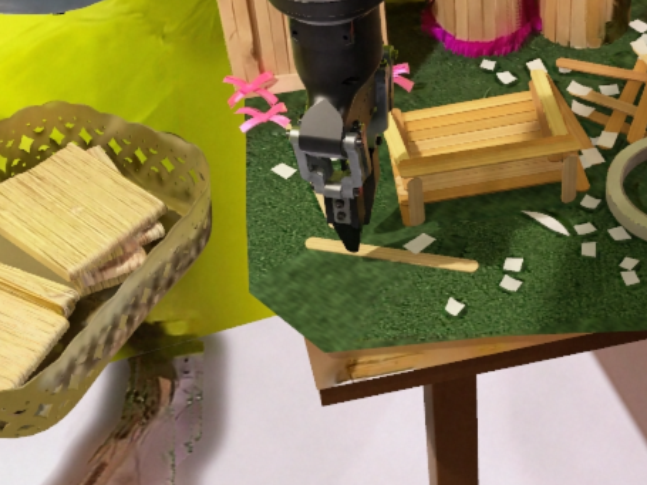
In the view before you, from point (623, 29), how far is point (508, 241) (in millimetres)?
222

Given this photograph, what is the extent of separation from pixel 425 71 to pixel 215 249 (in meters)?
0.336

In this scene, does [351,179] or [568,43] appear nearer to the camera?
[351,179]

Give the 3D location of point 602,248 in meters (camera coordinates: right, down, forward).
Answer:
(0.170, 0.003, 0.816)

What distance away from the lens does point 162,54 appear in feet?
3.437

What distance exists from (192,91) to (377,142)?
33.0 cm

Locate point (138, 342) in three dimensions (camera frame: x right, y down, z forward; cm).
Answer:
(-16.7, 9.0, 121.6)

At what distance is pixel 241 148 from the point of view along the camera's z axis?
1133 millimetres

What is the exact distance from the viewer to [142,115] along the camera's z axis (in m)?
1.089

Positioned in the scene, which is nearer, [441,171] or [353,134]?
[353,134]

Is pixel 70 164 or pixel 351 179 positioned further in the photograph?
pixel 70 164

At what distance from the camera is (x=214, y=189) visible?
1.161 metres

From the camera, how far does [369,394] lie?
2.564 ft

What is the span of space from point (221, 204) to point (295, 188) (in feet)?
0.995

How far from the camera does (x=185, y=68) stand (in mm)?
1063

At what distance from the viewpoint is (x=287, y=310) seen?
80.4 centimetres

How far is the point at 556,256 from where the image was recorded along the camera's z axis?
32.07 inches
